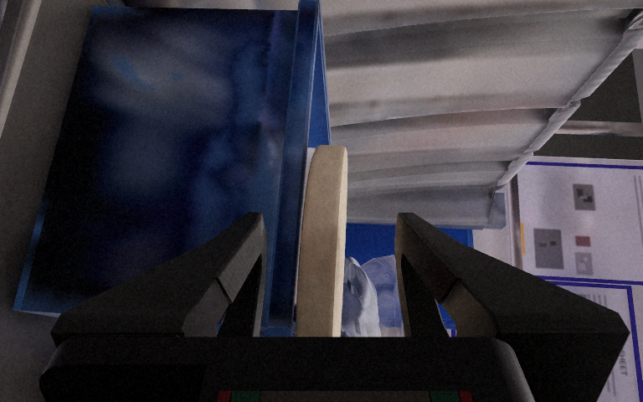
What depth does the camera see the surface at <270, 329> at, in millimeters? Format: JSON Answer: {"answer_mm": 160}
Guess how far the cream polishing disc at pixel <326, 310> is from the lens. (in millimeters) Format: JSON Answer: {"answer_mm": 145}
Work out how far the surface at <515, 311> is from the camera's viewpoint. (in millimeters) Format: JSON Answer: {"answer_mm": 77}
Camera-to-surface at <63, 172> range, in millimeters? Format: JSON Answer: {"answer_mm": 189}
does the camera sit more than 300mm from the surface at <489, 96>
Format: JSON Answer: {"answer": true}
Calculate the distance from the surface at <63, 172> to the cream polishing disc at pixel <326, 310>. (in millimeters) Format: JSON Answer: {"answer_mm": 119}
How far from the camera would you say the surface at <76, 286> is, in millimeters? Format: JSON Answer: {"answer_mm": 174}
Is the surface at <119, 354> or is the surface at <393, 116> the farther one from the camera? Format: JSON Answer: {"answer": "surface at <393, 116>"}
